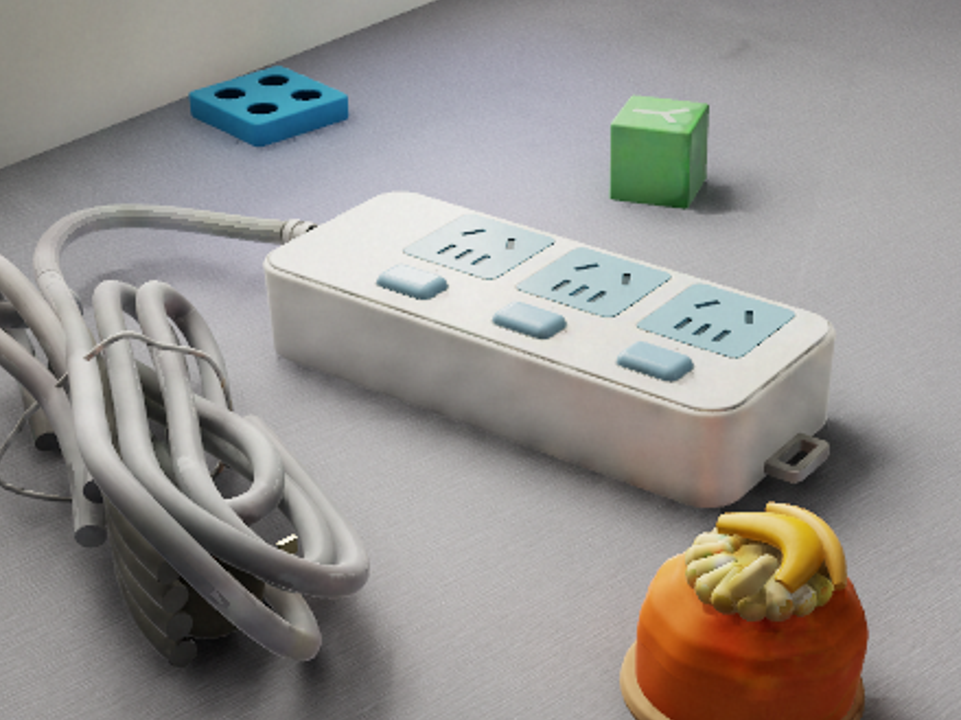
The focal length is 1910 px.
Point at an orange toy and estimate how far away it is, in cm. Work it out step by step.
Position in the image: (789, 637)
Edges: (637, 627), (866, 642)
Apparent span = √((866 − 637)² + (642 − 627)²) = 229 px
Actual span ≈ 5.3 cm
Depth = focal length × actual span ÷ apparent span = 1910 × 5.3 ÷ 229 = 44.2 cm
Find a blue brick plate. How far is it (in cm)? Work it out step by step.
Position in the image: (276, 117)
Edges: (206, 124), (332, 87)
Apparent span = √((332 − 206)² + (124 − 87)²) = 131 px
Actual span ≈ 5.1 cm
Depth = focal length × actual span ÷ apparent span = 1910 × 5.1 ÷ 131 = 74.4 cm
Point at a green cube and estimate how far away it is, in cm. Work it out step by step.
Position in the image: (679, 132)
Edges: (656, 205), (661, 99)
Apparent span = √((661 − 656)² + (205 − 99)²) = 106 px
Actual span ≈ 3.9 cm
Depth = focal length × actual span ÷ apparent span = 1910 × 3.9 ÷ 106 = 70.3 cm
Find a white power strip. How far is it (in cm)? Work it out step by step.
Position in the image: (522, 305)
Edges: (264, 261), (818, 429)
Apparent span = √((818 − 264)² + (429 − 261)²) = 579 px
Actual span ≈ 17.2 cm
Depth = focal length × actual span ÷ apparent span = 1910 × 17.2 ÷ 579 = 56.7 cm
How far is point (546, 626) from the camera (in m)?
0.477
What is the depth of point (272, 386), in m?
0.572
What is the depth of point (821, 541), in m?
0.432
